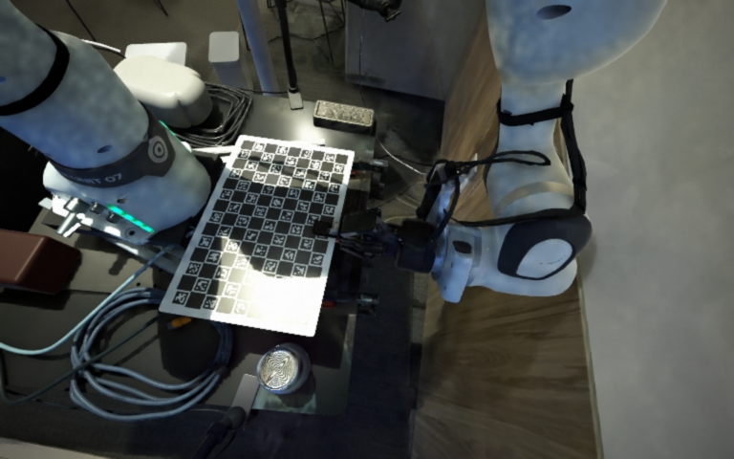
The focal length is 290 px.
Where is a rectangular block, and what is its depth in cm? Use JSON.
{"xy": [343, 119], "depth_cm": 61.9}
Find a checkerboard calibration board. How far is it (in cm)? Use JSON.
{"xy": [243, 262], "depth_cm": 40.1}
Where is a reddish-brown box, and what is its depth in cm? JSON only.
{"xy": [44, 255], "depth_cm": 41.8}
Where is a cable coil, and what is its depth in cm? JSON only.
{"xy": [76, 357], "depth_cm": 40.9}
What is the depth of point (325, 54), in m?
1.87
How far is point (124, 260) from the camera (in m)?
0.48
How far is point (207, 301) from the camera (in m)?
0.38
